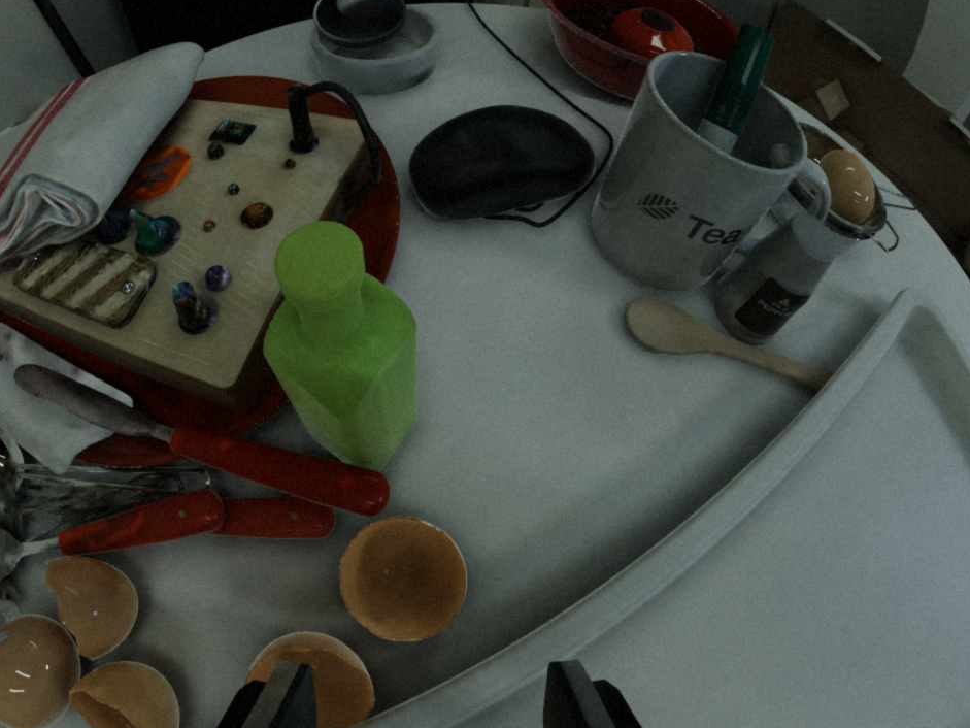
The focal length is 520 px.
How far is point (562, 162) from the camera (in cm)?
26.3
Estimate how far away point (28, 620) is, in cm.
14.2
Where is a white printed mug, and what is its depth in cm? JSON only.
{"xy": [650, 192], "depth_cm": 21.1}
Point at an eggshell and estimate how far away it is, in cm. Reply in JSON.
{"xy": [396, 577], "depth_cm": 18.9}
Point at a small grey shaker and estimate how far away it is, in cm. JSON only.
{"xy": [798, 243], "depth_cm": 18.8}
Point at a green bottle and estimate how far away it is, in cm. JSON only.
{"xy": [346, 403], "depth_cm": 13.8}
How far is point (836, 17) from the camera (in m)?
0.52
